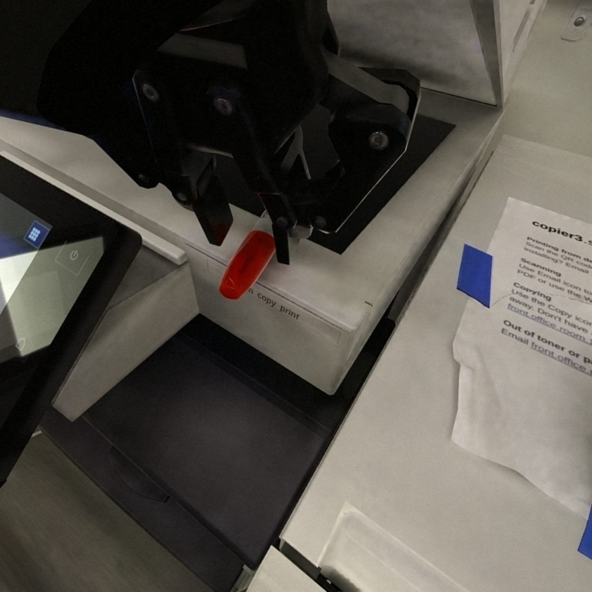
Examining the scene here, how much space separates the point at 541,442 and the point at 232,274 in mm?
186

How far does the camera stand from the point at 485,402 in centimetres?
17.8

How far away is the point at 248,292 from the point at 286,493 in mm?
183

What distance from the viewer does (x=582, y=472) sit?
159 mm

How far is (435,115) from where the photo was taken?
17.07 inches

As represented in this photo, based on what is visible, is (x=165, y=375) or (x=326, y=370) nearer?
(x=326, y=370)

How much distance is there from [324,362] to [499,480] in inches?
4.52

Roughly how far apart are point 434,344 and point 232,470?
212mm

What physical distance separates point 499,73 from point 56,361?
0.351 m

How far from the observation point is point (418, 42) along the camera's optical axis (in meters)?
0.219

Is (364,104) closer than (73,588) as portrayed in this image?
Yes

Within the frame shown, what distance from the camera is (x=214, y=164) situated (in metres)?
0.164

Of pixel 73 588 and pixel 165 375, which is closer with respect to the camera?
pixel 165 375

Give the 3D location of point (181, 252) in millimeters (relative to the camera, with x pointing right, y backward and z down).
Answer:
(-87, -245, -33)

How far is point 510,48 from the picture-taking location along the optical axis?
0.775 feet

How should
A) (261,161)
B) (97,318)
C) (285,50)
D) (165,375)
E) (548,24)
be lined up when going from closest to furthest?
(285,50) < (261,161) < (97,318) < (165,375) < (548,24)

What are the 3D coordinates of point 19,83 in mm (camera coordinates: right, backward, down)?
(-11, -13, -8)

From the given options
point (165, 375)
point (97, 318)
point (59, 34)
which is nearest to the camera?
point (59, 34)

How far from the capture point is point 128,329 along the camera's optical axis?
0.231m

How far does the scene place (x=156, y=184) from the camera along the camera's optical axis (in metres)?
0.157

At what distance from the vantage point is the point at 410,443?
16.4cm

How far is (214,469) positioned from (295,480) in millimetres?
74

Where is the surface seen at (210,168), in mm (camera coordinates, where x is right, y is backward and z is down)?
(-43, -163, -64)
